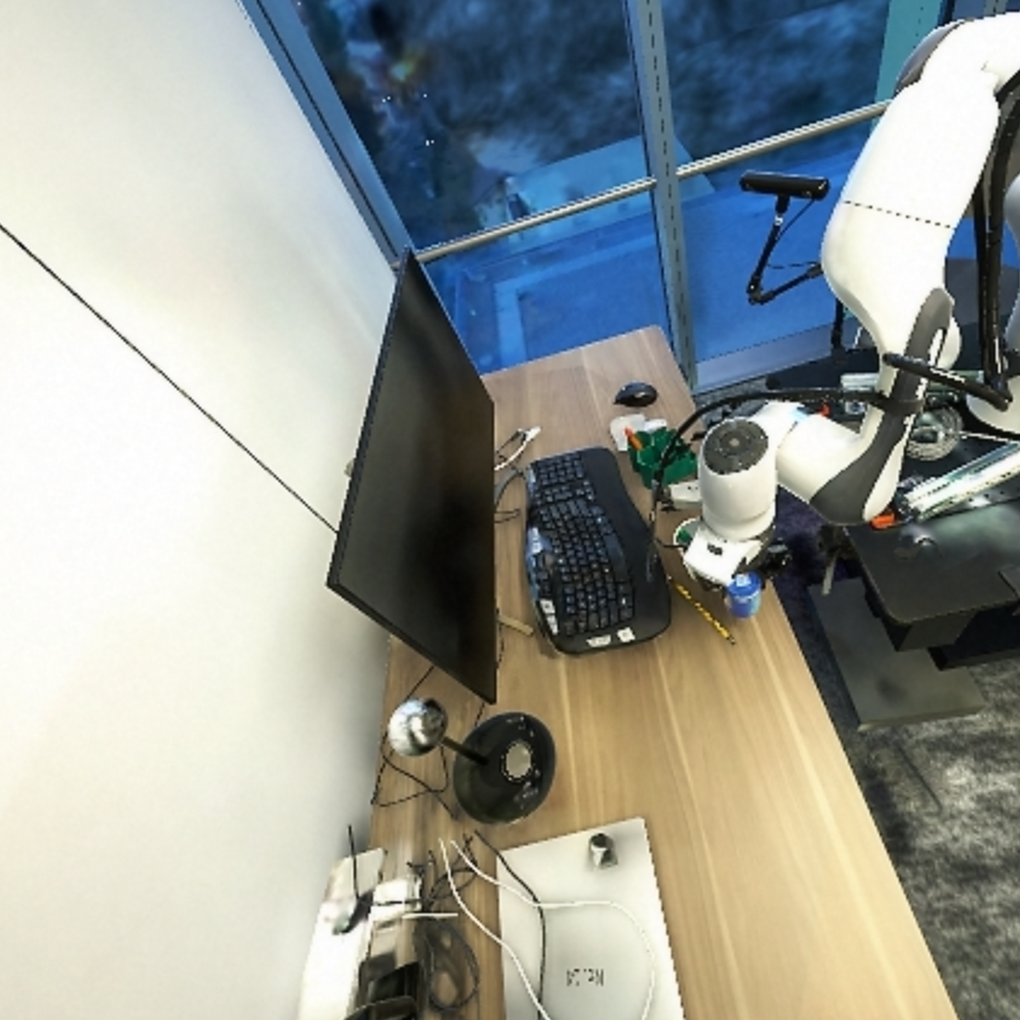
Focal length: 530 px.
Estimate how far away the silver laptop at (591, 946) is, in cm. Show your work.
Actual size ≈ 21.9 cm
Endpoints: (501, 965), (665, 932)
Size in the image = √((665 − 501)² + (965 − 932)²) = 167 px
Distance = focal length × actual size / size in the image = 530 × 21.9 / 167 = 69.5 cm
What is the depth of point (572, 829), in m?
0.782
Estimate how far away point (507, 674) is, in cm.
95.5
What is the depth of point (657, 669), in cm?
89.7
